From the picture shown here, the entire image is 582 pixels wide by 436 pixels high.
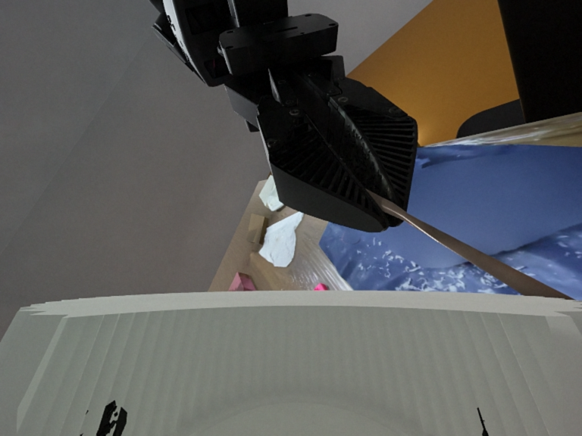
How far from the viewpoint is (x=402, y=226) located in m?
0.26

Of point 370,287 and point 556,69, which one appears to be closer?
point 370,287

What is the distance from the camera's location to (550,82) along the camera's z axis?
31.9 centimetres

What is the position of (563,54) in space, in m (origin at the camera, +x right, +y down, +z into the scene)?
(0.450, -0.270, 0.285)

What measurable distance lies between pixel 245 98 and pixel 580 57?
0.56 metres

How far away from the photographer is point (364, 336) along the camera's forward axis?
70 millimetres

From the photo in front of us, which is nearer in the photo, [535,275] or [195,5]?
[535,275]

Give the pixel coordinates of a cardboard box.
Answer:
[256,235]

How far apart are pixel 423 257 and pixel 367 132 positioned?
0.718 feet

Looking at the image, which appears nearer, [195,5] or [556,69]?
[195,5]

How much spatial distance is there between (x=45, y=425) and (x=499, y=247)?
0.945 feet

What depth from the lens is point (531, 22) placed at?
0.27 meters

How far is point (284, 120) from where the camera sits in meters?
0.08

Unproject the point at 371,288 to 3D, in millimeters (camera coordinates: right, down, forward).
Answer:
(120, 105, 257)

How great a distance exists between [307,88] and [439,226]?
23.0 centimetres

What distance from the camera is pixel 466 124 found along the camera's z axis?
699 mm

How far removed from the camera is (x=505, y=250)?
169 millimetres

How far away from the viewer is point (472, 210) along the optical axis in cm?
20.1

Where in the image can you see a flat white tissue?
(282, 249)
